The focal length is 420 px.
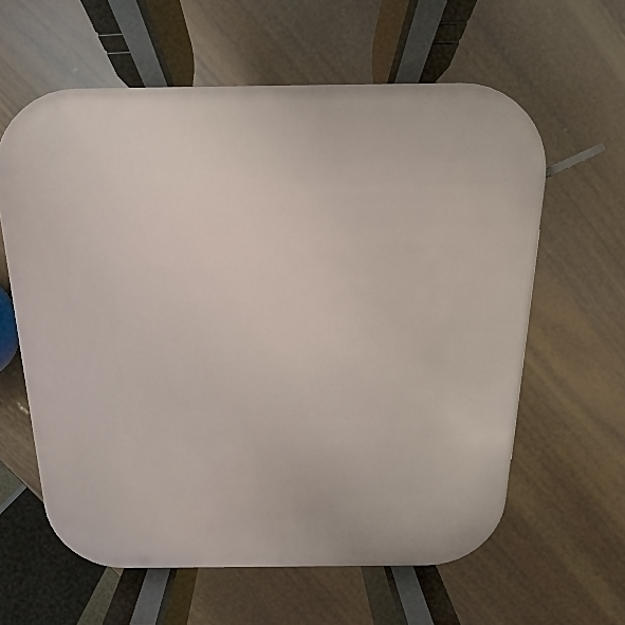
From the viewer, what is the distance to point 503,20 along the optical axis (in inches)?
8.09

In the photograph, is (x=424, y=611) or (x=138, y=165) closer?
(x=138, y=165)

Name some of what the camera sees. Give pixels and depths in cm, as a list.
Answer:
- pink square box (286, 298): 7.5 cm

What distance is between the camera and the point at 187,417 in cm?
8.0

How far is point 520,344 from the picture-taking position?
0.271ft

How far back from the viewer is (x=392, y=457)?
85 mm

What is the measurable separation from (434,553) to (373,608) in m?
0.028

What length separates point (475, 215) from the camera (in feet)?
0.244

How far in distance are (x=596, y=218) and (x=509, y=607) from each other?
0.236 meters

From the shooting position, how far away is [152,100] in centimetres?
6.5

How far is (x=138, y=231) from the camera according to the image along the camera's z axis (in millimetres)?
69

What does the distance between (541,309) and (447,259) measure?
19.0 cm

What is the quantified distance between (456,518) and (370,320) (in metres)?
0.047

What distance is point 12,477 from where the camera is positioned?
45.61 inches

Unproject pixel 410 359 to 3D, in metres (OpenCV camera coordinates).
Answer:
(0.018, 0.009, 0.080)

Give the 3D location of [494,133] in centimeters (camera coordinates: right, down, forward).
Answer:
(3.0, -3.0, 7.2)
